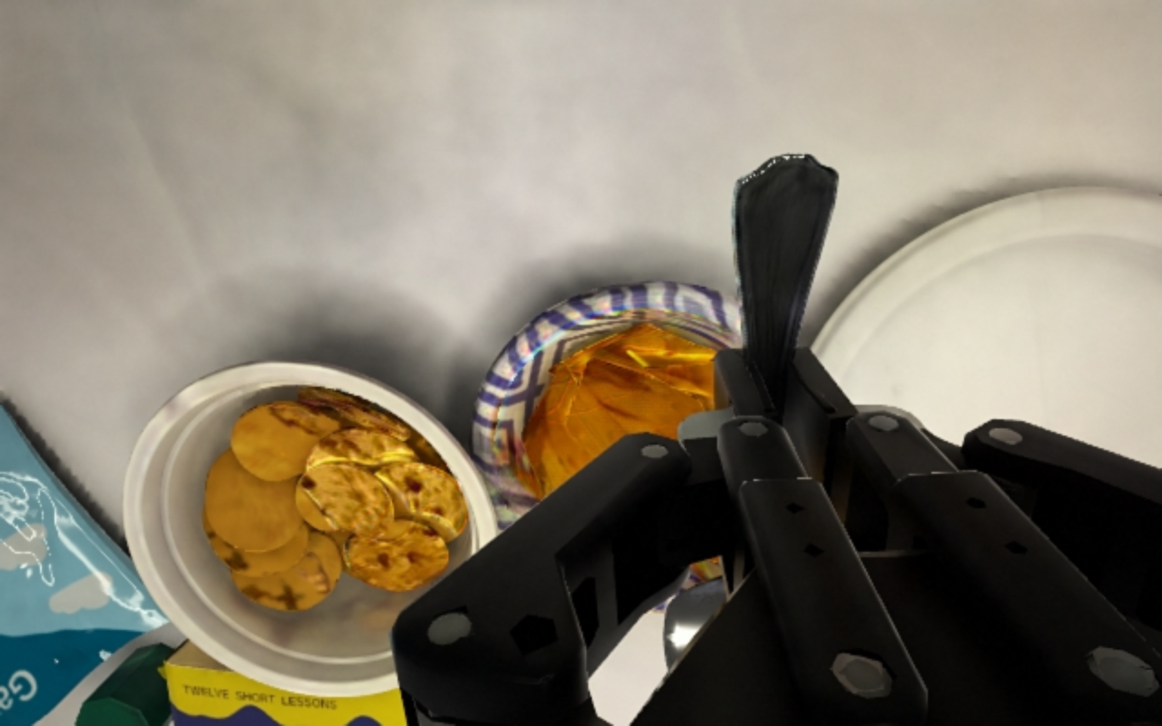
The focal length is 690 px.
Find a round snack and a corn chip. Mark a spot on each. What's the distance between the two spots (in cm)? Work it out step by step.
Round snack: pixel (362, 490), depth ≈ 29.7 cm
Corn chip: pixel (636, 343), depth ≈ 29.2 cm
Gap across the image ≈ 13.4 cm
Depth gap = 29.7 − 29.2 = 0.5 cm
Distance = √(gap across the image² + depth gap²) = √(13.4² + 0.5²) = 13.4 cm
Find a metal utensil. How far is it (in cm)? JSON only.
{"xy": [770, 209], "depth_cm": 13.5}
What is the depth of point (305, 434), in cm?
29.3
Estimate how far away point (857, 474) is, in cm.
12.2
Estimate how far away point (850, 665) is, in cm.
6.9
